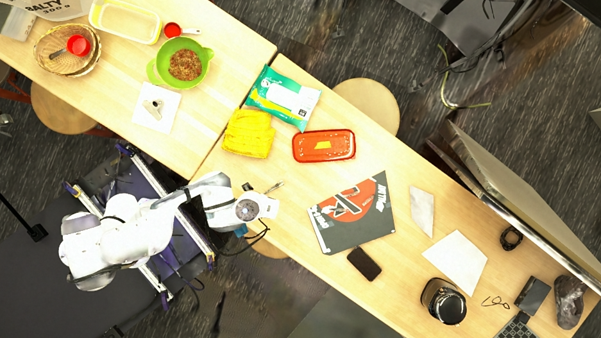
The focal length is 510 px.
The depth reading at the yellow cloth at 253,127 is 1.9 m.
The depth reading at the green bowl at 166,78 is 1.9 m.
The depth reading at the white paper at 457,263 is 1.9 m.
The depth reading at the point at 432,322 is 1.9 m.
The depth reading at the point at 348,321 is 2.9 m.
